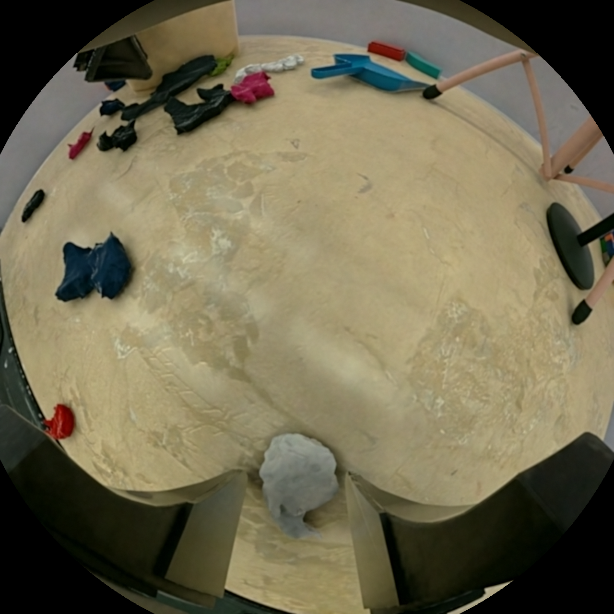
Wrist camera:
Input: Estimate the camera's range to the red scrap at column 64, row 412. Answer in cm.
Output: 10.2cm.
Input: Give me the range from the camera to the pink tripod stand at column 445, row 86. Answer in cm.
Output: 15.5cm.
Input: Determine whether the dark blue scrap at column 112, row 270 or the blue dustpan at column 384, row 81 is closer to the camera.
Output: The dark blue scrap.
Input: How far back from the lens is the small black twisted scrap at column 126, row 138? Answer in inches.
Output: 6.2in.
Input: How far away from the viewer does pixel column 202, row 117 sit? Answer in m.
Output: 0.162m.
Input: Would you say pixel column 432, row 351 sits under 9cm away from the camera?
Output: No.
